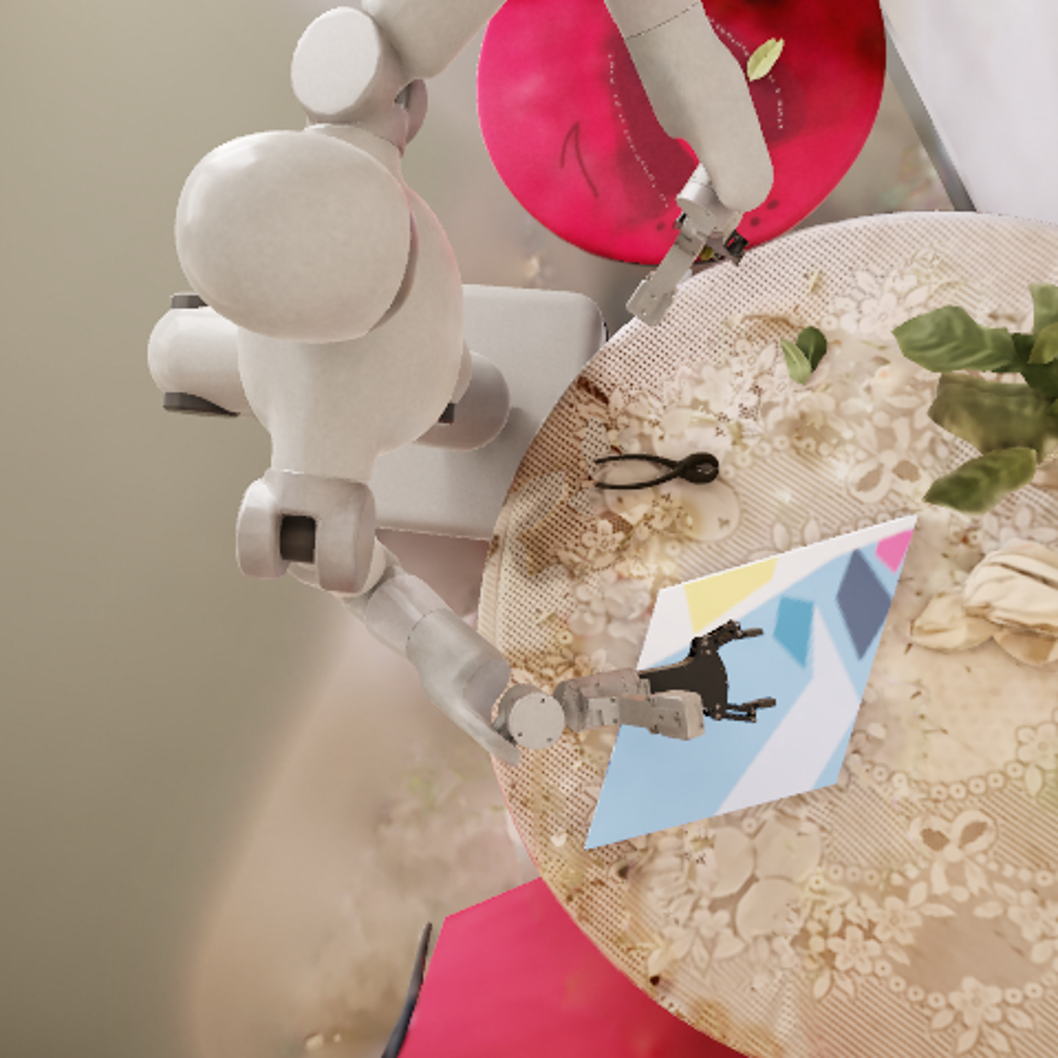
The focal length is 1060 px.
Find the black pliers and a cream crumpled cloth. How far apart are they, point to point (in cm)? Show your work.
Black pliers: pixel (695, 474), depth ≈ 138.2 cm
Cream crumpled cloth: pixel (1001, 607), depth ≈ 129.1 cm
Offset in the image plane ≈ 39.0 cm
Depth offset = 138.2 − 129.1 = 9.1 cm
Total distance = √(offset in the image plane² + depth offset²) = √(39.0² + 9.1²) = 40.0 cm
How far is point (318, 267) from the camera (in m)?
0.733
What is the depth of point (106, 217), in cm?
241.2
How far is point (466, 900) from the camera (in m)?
2.285
